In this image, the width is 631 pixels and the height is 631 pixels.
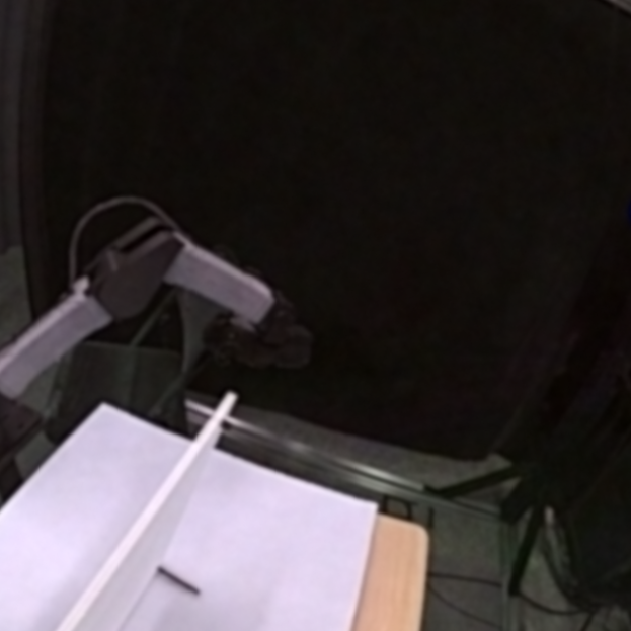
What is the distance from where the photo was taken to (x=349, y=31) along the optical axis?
3.060 feet

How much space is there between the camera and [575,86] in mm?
904

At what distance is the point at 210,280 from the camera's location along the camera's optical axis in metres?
0.536

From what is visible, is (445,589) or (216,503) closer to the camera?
(216,503)

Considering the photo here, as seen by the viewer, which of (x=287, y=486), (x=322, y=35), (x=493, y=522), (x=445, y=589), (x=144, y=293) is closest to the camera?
(x=144, y=293)

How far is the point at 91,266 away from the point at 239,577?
0.452m

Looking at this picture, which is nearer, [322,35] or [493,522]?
[322,35]

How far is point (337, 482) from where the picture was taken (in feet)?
4.596

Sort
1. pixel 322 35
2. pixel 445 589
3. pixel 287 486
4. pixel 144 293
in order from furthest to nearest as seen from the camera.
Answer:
1. pixel 445 589
2. pixel 322 35
3. pixel 287 486
4. pixel 144 293

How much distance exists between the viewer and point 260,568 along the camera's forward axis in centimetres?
45.5

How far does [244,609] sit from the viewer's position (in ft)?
1.308

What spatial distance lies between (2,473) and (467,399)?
1.300 metres

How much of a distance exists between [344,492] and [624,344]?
1.054m

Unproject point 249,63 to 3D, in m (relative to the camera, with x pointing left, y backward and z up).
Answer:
(0.159, -1.001, 0.721)

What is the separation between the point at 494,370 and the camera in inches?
48.71

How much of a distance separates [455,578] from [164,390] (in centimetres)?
111.5

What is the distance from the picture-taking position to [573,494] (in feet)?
4.364

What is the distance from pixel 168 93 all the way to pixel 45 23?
59.8 centimetres

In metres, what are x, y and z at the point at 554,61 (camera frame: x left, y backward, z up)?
(-0.714, -0.887, 0.726)

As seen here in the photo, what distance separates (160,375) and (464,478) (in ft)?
4.219

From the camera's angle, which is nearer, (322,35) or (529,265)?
(322,35)

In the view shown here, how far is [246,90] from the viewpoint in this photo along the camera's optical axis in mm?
1042

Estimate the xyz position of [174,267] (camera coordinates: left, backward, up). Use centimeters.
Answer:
(17.5, -48.9, 6.2)
